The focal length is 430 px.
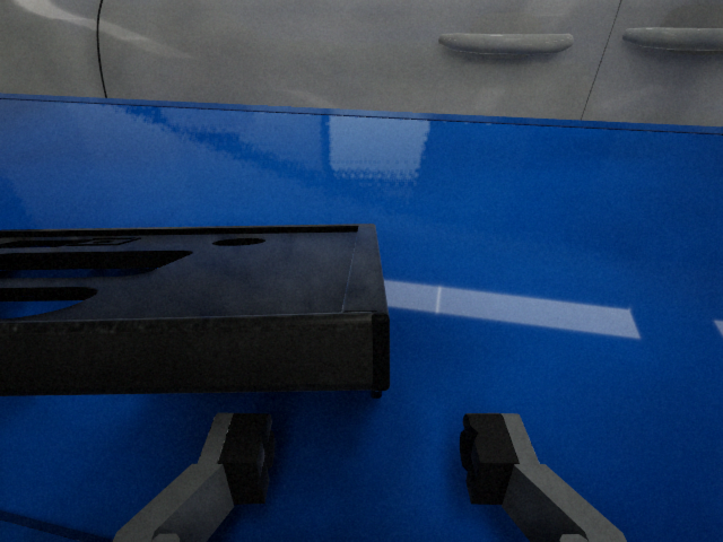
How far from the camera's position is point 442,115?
404mm

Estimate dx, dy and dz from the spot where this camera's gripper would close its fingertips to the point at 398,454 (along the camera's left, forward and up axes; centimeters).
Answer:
(-1.1, 1.9, -1.7)

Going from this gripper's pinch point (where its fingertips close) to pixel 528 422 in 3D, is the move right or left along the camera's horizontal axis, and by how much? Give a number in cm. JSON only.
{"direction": "right", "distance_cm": 5.7}

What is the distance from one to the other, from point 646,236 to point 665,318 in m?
0.069

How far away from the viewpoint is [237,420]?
0.377 ft

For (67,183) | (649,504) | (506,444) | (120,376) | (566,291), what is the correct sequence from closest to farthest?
(120,376) < (506,444) < (649,504) < (566,291) < (67,183)

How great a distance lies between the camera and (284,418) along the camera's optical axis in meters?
0.155

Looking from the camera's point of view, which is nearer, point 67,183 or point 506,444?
point 506,444

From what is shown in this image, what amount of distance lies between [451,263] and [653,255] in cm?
10.7

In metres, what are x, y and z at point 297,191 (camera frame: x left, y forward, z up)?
(0.044, 0.291, 0.054)

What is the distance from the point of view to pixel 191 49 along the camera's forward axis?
2.885 feet

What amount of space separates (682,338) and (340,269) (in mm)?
152

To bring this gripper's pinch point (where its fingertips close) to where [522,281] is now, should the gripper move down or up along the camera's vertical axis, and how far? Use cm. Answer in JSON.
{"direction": "up", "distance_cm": 3.9}

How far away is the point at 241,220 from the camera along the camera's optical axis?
263 mm

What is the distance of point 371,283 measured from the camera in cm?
10.5

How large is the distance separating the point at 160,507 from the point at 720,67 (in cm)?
95.5

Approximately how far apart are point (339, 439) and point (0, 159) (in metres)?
0.378

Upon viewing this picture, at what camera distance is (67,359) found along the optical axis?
8.4 centimetres

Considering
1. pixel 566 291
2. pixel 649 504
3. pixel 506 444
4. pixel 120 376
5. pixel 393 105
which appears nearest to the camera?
pixel 120 376

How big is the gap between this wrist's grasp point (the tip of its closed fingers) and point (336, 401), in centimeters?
3.7

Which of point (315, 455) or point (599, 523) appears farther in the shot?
point (315, 455)

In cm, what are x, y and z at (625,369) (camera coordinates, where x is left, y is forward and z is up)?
(-10.4, 16.8, -3.9)

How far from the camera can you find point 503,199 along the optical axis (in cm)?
27.6

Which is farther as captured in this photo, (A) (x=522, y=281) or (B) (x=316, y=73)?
(B) (x=316, y=73)

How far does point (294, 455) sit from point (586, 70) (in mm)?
834

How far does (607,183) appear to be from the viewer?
290 millimetres

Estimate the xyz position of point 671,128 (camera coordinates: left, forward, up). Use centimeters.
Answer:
(-26.6, 36.6, 12.3)
